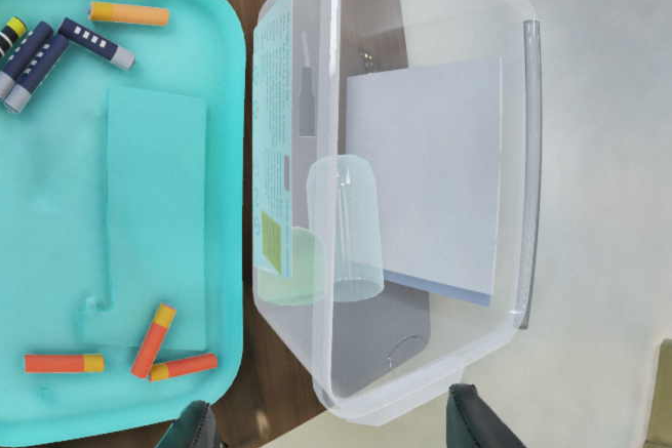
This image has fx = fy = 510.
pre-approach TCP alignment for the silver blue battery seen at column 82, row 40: Left 11.5 centimeters / up 4.5 centimeters.
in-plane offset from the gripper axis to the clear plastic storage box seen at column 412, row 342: Right 5.1 centimeters / down 11.3 centimeters.
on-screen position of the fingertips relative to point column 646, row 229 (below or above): Below.
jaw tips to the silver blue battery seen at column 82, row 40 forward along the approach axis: 17.1 centimeters.
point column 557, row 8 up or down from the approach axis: Up.
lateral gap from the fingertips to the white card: Right 7.6 centimeters.
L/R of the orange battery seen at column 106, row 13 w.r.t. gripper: Left.
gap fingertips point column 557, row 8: 30.7 centimeters.
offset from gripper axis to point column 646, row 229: Right 21.6 centimeters / down 7.3 centimeters.
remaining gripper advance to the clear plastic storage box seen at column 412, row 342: 12.9 centimeters.
